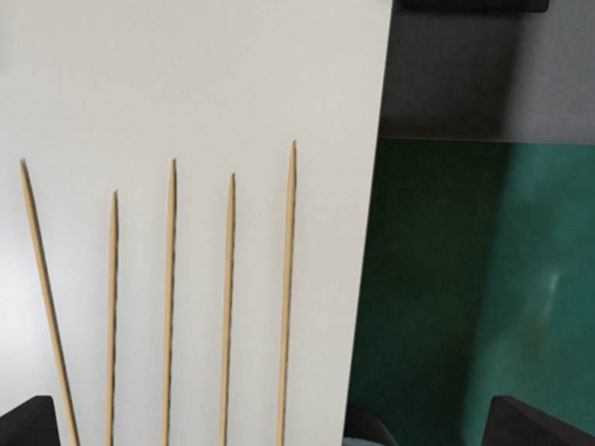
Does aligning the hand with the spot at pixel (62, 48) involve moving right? nope
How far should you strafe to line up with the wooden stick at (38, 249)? 3.3 inches left
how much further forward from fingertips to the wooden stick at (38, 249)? about 5.9 inches
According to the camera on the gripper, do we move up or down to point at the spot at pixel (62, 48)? up
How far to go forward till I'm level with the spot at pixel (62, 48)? about 6.4 inches
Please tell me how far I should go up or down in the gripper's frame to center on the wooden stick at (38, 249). 1.4 inches down
